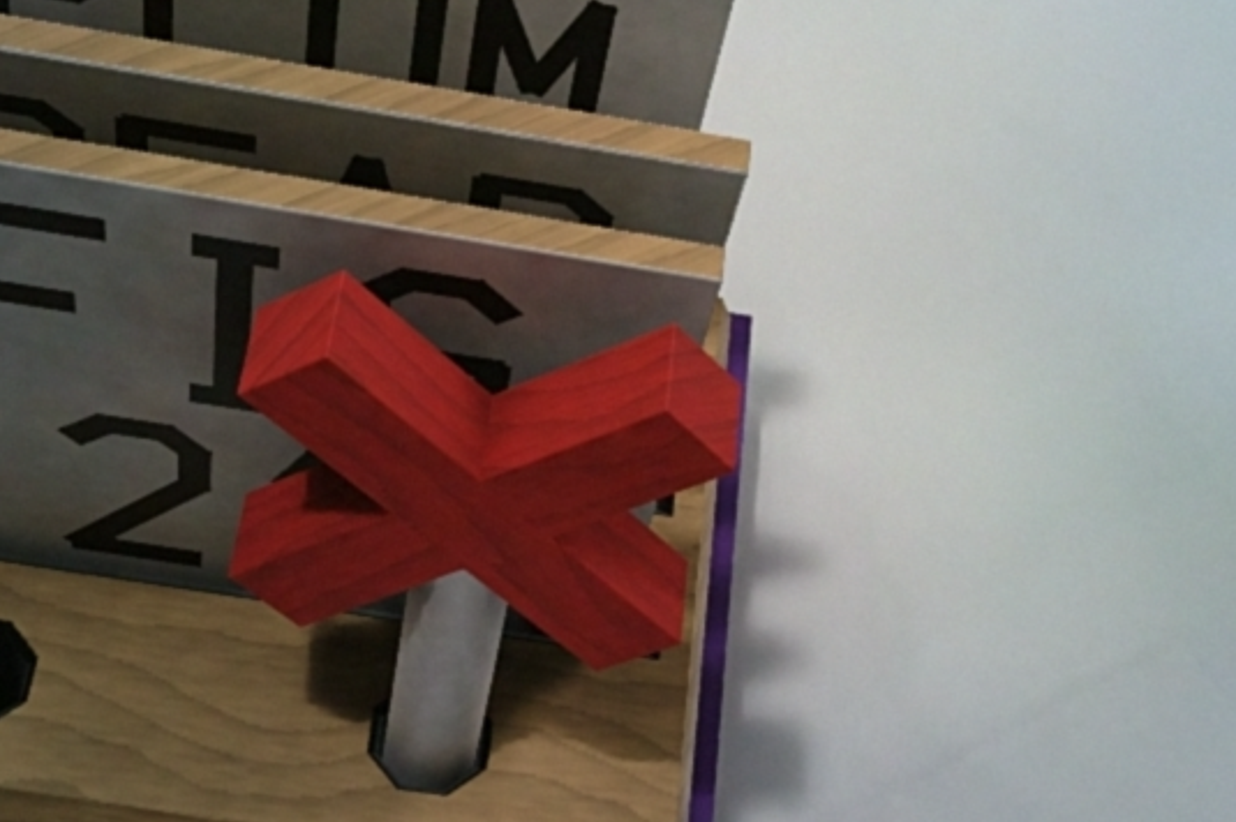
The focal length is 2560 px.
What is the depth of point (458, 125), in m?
0.29
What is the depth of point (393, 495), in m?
0.28
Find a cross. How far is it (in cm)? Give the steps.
Position in the image: (458, 502)
Endpoints: (242, 507), (685, 577)
Size in pixels = √((685 - 242)² + (577 - 507)²) = 448 px
Real size ≈ 5.4 cm
Distance = focal length × real size / size in pixels = 2560 × 5.4 / 448 = 30.9 cm
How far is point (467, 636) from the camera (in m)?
0.31
